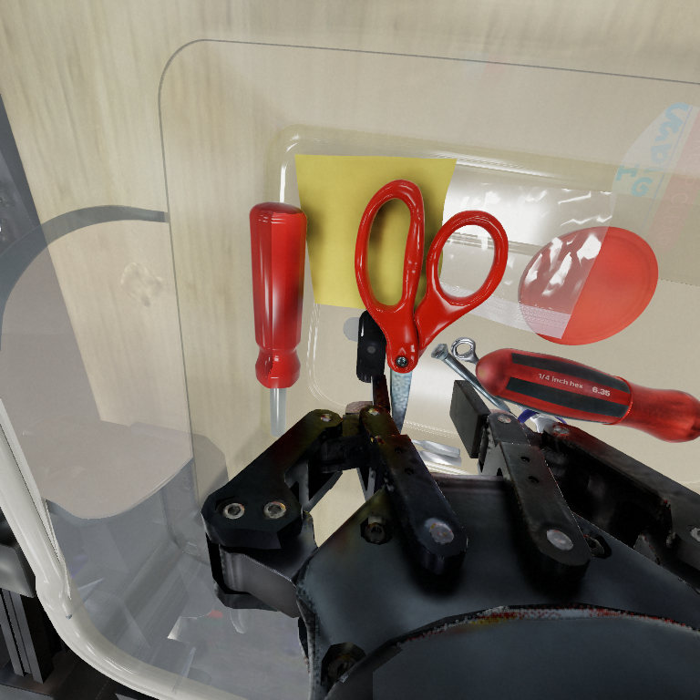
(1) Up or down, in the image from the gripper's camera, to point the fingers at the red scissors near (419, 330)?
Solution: up
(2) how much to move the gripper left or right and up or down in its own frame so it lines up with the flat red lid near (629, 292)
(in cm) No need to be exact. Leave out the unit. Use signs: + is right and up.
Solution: (10, 5)
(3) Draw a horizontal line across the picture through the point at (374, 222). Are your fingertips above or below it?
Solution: below
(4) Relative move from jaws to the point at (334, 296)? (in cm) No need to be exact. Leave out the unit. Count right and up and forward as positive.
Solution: (-5, 5, 3)
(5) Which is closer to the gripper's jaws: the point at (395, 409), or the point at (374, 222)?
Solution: point at (395, 409)
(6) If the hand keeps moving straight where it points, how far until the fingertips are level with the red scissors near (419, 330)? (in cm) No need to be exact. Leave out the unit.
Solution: 1
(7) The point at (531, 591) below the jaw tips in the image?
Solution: yes
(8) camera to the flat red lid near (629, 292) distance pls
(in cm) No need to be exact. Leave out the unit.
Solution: 15
